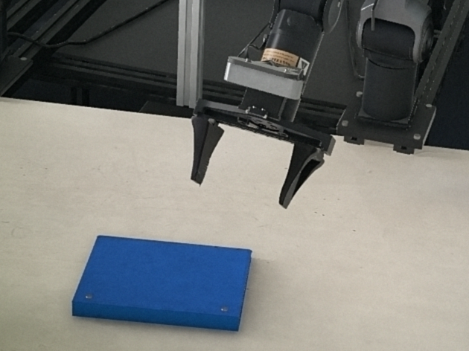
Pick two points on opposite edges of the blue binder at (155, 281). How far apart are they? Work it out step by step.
Physical size ≈ 19.0 cm
Edges: (82, 275), (245, 290)
Size in the image = √((245 − 82)² + (290 − 275)²) = 164 px
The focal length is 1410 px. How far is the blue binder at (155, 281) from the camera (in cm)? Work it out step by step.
Distance from the camera = focal length × physical size / size in the image = 1410 × 19.0 / 164 = 163.4 cm
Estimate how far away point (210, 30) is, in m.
2.310
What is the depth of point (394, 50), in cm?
194.6
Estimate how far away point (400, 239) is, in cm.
179.6
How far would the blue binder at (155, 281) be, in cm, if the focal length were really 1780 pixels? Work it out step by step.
Distance from the camera = focal length × physical size / size in the image = 1780 × 19.0 / 164 = 206.2 cm
